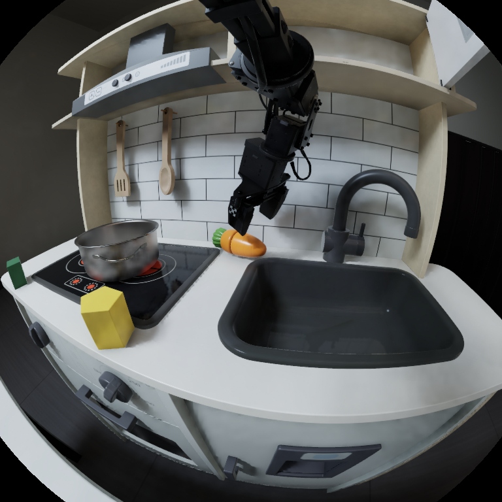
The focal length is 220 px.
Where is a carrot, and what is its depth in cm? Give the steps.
Position in the image: (255, 245)
Edge pixels: (230, 242), (266, 247)
Size in the image = sqrt((266 - 230)^2 + (247 - 242)^2) = 36 px
Real size ≈ 5.1 cm
Depth = focal length * real size / size in the image = 220 * 5.1 / 36 = 31.2 cm
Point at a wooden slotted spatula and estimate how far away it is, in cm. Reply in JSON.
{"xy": [123, 180], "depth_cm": 34.2}
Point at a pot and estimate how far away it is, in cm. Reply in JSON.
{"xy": [118, 239], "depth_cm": 29.9}
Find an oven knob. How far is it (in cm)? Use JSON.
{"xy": [37, 332], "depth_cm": 18.1}
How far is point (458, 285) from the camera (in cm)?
21.8
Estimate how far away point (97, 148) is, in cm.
32.6
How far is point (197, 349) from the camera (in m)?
0.149
